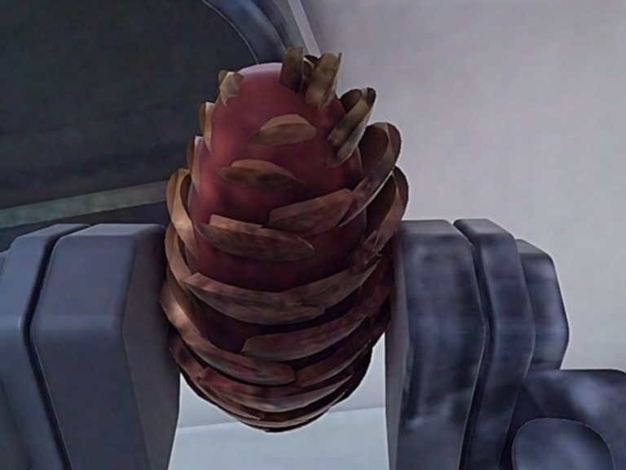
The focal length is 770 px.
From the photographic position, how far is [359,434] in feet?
1.12

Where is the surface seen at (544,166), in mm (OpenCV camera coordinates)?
(65, -19, 215)

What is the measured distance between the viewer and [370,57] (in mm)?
189

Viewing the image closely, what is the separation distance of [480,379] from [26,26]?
0.479 ft

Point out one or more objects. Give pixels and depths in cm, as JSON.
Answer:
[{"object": "pine cone", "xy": [298, 247], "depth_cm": 9.1}]

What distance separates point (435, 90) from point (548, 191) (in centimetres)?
5.3

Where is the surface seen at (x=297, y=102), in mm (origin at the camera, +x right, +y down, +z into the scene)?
(-2, -15, 88)

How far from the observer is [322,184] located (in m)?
0.09

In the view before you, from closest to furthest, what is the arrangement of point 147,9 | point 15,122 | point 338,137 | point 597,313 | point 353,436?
point 338,137 < point 147,9 < point 15,122 < point 597,313 < point 353,436

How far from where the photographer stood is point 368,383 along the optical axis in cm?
33.0

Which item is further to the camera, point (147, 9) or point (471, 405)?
point (147, 9)

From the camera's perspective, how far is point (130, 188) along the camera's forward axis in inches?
8.31

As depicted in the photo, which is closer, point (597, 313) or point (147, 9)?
point (147, 9)

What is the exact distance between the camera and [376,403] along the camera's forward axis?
34.6 centimetres

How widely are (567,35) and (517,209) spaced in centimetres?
6.5

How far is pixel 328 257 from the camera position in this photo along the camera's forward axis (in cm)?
9.6

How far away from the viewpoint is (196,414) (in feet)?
1.21
